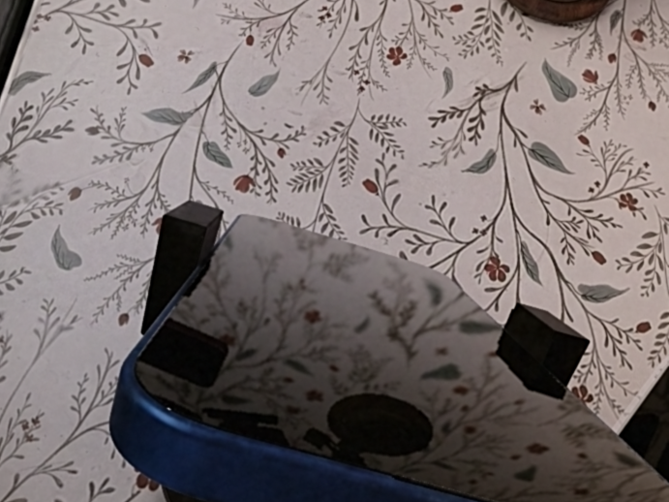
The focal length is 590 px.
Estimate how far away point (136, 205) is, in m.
0.358
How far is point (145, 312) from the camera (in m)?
0.113
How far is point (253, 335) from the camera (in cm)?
8.2
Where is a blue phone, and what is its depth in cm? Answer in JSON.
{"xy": [380, 418], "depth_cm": 6.9}
